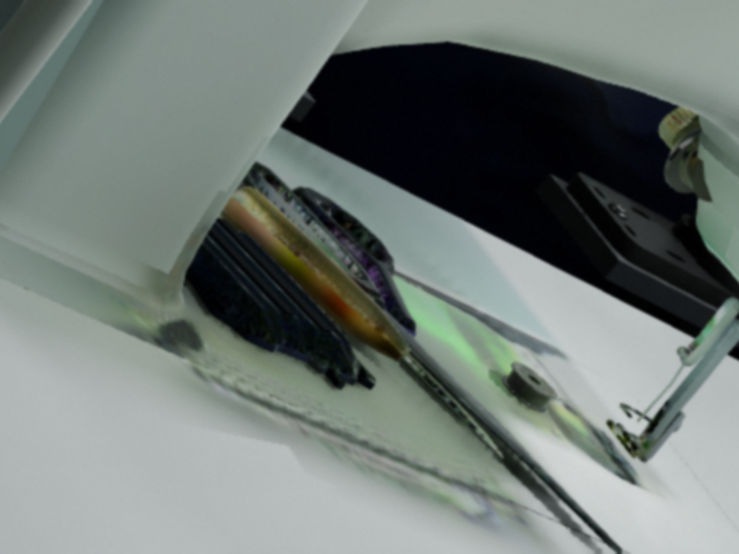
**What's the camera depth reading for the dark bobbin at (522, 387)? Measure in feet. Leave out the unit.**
5.0

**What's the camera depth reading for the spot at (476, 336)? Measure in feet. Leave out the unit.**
5.2

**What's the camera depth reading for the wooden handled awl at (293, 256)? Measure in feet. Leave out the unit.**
4.8

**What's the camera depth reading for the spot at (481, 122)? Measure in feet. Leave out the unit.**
7.3

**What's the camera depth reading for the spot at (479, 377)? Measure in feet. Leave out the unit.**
5.0

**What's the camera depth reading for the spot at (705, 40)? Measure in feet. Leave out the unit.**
4.6

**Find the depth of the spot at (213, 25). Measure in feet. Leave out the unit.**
4.2

